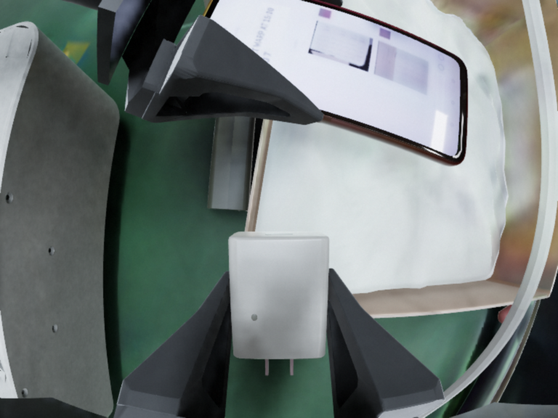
Q1. Does the gap between the lens and the white cable at [545, 78] exceed 3 cm? Yes or no?
A1. yes

Q2. Does the gap between the lens and the white charger plug at [264, 268] exceed 6 cm? Yes or no?
A2. yes

Q3. Does the gap between the lens and the surface at [498, 48] exceed 17 cm? Yes or no?
A3. yes

Q4. Does the gap between the lens and the surface at [65, 276] exceed 40 cm? Yes or no?
A4. no

Q5. Does the gap between the lens and the surface at [148, 85] exceed 6 cm? Yes or no?
A5. yes

Q6. Does the gap between the lens and the surface at [386, 232] exceed 46 cm? Yes or no?
A6. no

Q7. Tell me the distance from the viewpoint to the surface at [372, 133].
A7. 13.6 cm

Q8. More than 8 cm between the camera and the surface at [48, 86]? Yes or no?
A8. yes

